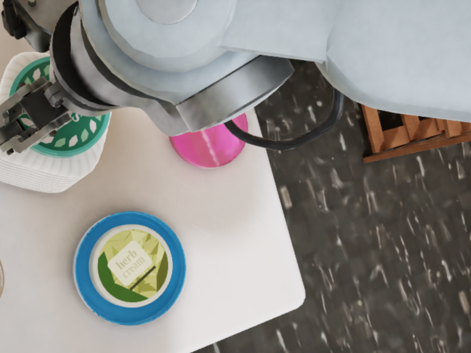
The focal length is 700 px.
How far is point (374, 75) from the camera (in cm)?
27.8
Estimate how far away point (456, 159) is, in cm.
153.8
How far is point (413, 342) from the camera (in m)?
1.477
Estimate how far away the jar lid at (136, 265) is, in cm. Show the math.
Actual size ≈ 9.8 cm
Edges: (88, 265), (172, 265)
Size in pixels = 172 − 88 = 84 px
Distance = focal length × actual size / size in pixels = 700 × 9.8 / 84 = 81.7 cm
